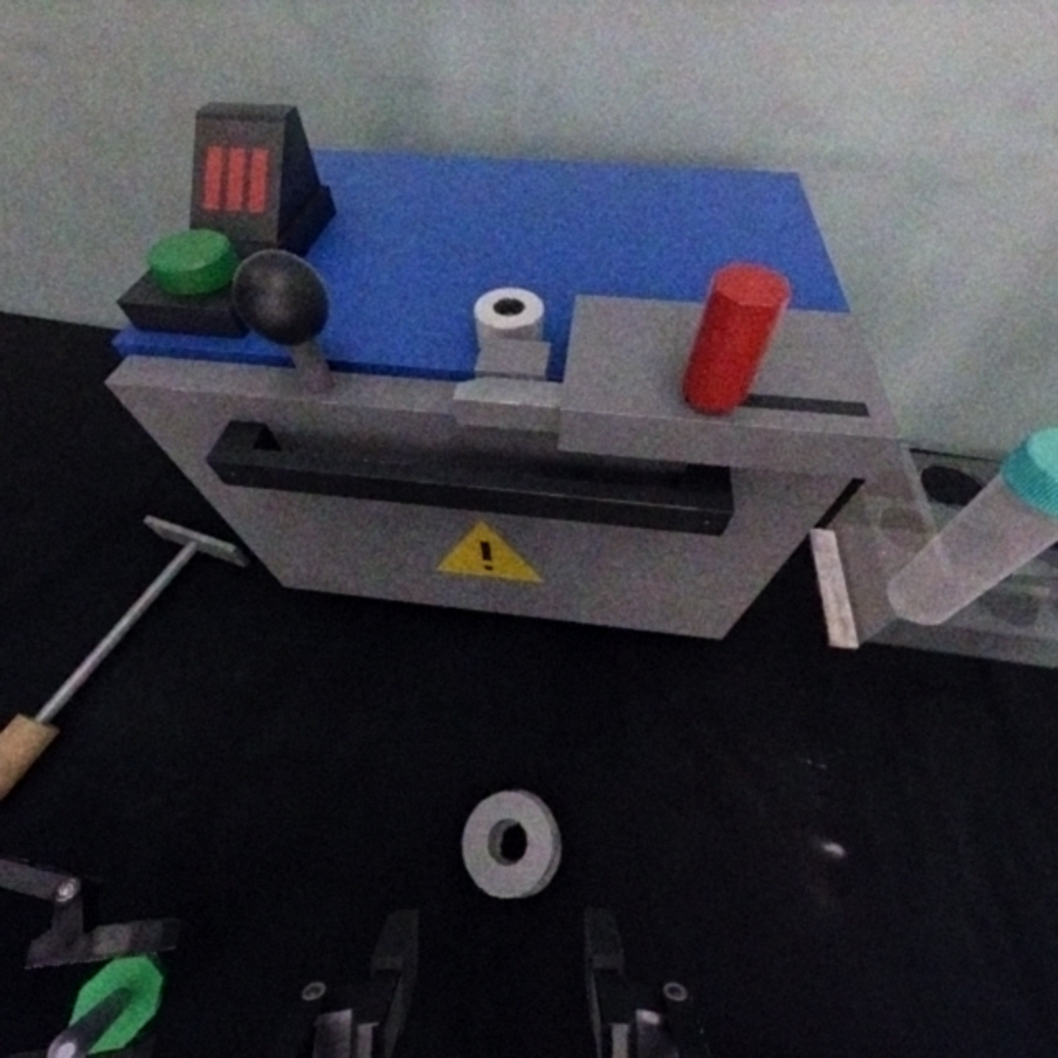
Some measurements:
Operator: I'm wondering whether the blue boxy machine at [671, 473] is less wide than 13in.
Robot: yep
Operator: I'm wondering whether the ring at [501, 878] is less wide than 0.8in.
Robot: nope
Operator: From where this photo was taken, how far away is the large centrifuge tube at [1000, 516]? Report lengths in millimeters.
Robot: Close to 194mm.
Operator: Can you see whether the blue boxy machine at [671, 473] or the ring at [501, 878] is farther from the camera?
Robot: The ring is the more distant one.
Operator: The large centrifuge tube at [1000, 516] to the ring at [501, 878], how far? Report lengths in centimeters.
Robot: Straight line: 23.7cm.
